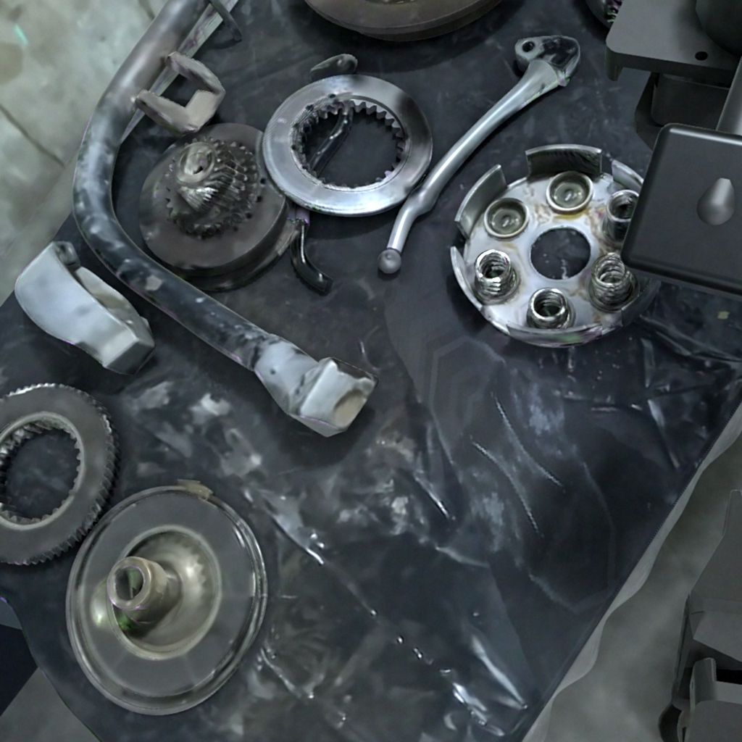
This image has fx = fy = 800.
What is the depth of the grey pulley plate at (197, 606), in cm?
41.8
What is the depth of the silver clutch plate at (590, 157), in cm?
43.7
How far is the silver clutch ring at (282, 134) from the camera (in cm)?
46.6
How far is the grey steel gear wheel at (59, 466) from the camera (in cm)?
45.8
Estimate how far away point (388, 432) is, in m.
0.42
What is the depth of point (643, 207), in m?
0.22
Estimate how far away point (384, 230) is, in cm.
46.0
